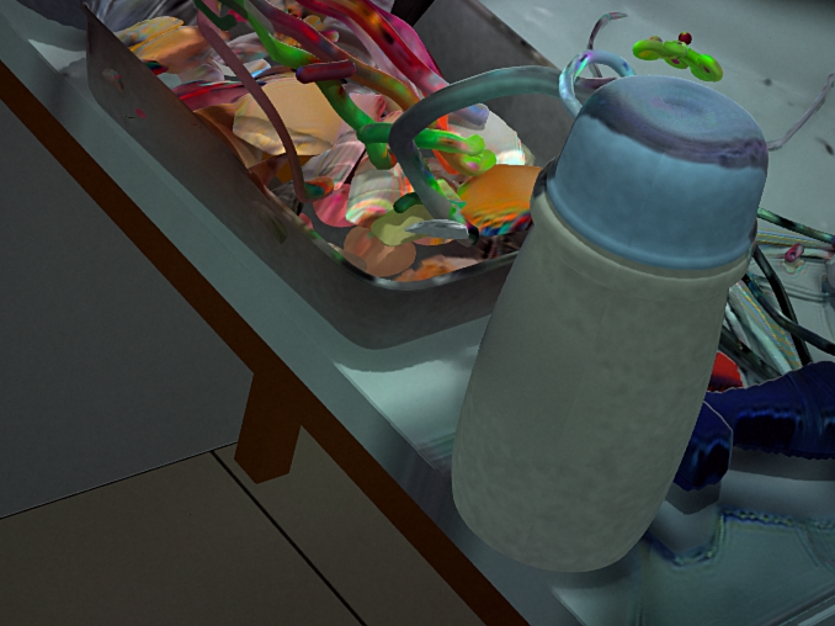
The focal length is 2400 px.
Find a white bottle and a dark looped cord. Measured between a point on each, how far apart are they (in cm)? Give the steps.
White bottle: pixel (629, 401), depth ≈ 83.4 cm
Dark looped cord: pixel (786, 318), depth ≈ 99.9 cm
Gap across the image ≈ 8.6 cm
Depth gap = 99.9 − 83.4 = 16.5 cm
Distance = √(gap across the image² + depth gap²) = √(8.6² + 16.5²) = 18.6 cm
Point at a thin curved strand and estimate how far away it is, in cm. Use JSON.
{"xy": [782, 138], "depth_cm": 116.7}
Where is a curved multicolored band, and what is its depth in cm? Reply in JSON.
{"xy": [435, 109], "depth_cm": 90.8}
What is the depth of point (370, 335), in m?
0.960
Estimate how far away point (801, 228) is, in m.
1.094
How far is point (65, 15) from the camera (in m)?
1.102
